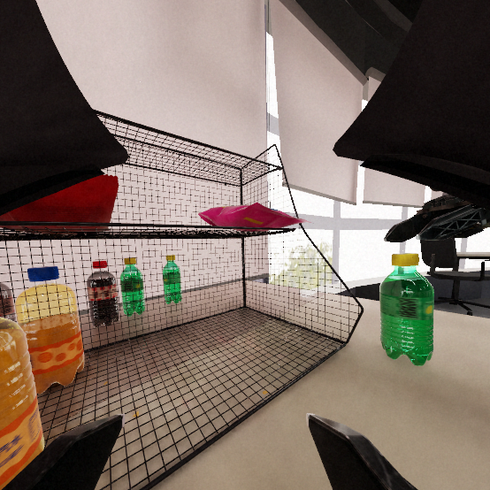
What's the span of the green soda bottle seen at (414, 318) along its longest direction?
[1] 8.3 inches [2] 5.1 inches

[2]

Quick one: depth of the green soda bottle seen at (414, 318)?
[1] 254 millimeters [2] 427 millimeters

[1]

